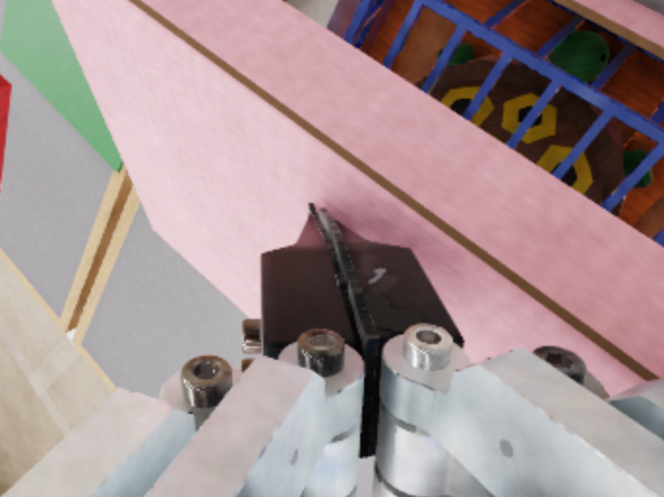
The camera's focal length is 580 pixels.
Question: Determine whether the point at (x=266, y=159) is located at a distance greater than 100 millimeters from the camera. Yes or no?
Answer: yes

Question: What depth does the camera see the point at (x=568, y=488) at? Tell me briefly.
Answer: The point at (x=568, y=488) is at a depth of 52 millimeters.

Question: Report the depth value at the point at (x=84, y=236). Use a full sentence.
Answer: The picture puts the point at (x=84, y=236) at a depth of 483 millimeters.

